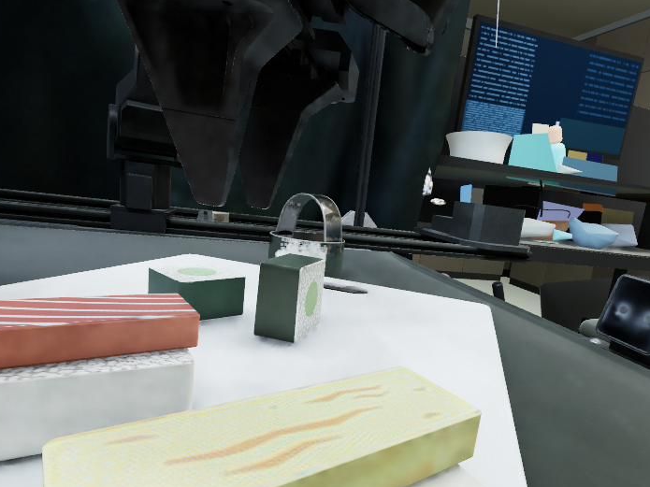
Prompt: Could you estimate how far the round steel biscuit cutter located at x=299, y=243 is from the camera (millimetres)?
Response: Roughly 390 mm.

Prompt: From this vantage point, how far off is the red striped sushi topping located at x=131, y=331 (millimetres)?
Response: Roughly 125 mm.

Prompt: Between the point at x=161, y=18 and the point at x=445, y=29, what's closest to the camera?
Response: The point at x=161, y=18.

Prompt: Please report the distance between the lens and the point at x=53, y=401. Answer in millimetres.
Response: Roughly 113 mm.

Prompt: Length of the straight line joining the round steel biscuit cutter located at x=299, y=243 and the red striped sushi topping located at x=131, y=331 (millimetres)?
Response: Roughly 268 mm.

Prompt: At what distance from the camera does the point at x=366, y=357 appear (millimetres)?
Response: Roughly 199 mm.

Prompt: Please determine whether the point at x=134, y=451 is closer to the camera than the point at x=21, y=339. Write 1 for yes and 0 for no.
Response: 1

